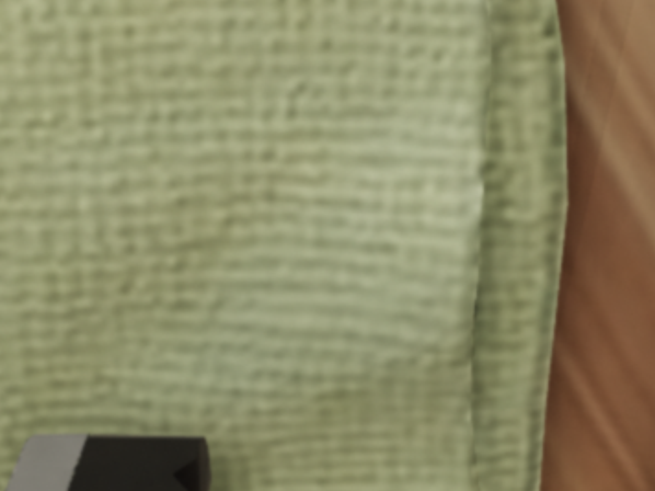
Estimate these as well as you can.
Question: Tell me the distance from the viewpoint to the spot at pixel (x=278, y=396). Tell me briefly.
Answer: 14.8 centimeters, roughly.

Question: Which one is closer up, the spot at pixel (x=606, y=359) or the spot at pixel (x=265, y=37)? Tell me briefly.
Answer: That would be the spot at pixel (x=265, y=37).

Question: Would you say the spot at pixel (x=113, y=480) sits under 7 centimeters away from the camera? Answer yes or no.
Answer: no

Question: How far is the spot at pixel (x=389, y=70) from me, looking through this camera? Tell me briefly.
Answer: Roughly 13.4 centimeters from the viewpoint.

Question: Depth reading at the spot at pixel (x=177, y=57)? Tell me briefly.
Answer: It's roughly 13.5 centimeters from the lens.

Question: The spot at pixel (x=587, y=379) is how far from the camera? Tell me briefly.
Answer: I'd say 15.7 centimeters.

